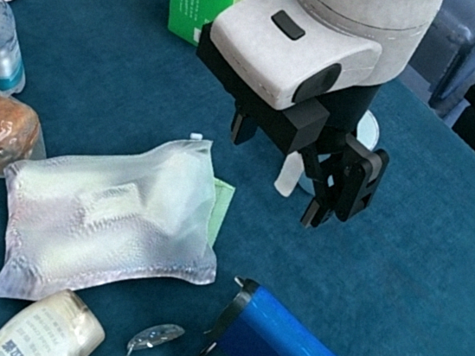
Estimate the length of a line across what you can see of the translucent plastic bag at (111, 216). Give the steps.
True size ≈ 21.2 cm
Edges: (6, 227), (213, 207)
Size in the image = √((213 − 6)² + (227 − 207)²) = 208 px
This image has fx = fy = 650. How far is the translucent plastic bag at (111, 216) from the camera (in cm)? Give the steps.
Depth = focal length × true size / size in the image = 650 × 21.2 / 208 = 66.2 cm
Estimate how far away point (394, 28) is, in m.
0.351
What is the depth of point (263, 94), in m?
0.351
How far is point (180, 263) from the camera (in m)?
0.651
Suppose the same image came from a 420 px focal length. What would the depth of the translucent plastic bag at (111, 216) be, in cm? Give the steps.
Depth = focal length × true size / size in the image = 420 × 21.2 / 208 = 42.8 cm
